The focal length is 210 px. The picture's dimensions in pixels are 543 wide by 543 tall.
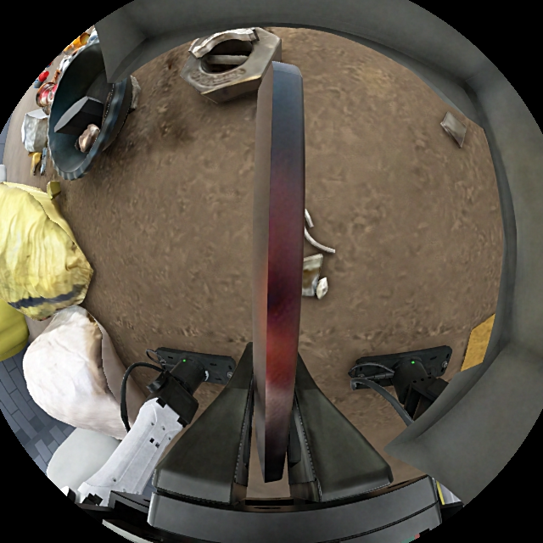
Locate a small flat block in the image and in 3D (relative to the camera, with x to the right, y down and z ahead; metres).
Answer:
(451, 120), at (0.288, -0.242, 0.181)

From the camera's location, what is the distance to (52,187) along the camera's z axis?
333 millimetres

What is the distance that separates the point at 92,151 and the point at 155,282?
28.7 centimetres

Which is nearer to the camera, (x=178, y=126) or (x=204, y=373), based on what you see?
(x=178, y=126)

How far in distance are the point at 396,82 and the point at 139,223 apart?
0.521m

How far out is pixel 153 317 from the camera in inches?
15.56

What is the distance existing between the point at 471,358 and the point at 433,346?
13.1cm

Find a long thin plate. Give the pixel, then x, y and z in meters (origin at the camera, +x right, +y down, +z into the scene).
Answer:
[277,179], at (0.001, -0.020, 0.044)

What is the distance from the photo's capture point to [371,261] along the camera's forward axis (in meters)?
0.281

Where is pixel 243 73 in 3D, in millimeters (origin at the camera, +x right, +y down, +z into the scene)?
(-39, -272, 194)

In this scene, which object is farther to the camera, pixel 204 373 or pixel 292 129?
pixel 204 373

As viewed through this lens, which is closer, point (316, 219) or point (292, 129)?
point (292, 129)

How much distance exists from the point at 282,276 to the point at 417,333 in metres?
0.365

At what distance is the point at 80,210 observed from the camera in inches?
14.88

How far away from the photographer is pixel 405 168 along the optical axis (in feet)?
0.769

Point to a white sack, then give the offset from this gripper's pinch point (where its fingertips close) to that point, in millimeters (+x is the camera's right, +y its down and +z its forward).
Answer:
[71, 367], offset (-415, 162, 159)

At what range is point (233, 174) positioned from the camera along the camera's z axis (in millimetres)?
287

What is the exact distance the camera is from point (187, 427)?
0.510 m

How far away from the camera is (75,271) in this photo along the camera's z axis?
1.207ft

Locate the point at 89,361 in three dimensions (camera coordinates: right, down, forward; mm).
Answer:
(-400, 199, 307)
